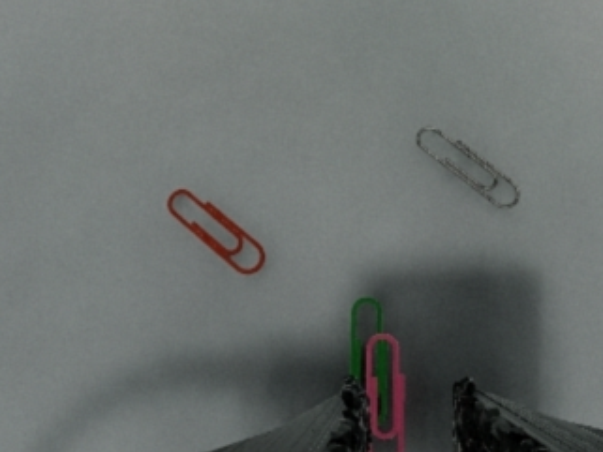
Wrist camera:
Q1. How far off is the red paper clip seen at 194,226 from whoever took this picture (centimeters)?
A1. 11.8 centimeters

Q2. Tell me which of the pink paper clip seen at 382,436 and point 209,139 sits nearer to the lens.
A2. the pink paper clip seen at 382,436

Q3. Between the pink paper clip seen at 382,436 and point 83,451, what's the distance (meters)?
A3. 0.070 meters

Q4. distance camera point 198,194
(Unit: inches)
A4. 4.8 inches

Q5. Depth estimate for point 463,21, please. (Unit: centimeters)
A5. 12.6 centimeters

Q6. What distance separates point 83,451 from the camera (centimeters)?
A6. 11.1 centimeters

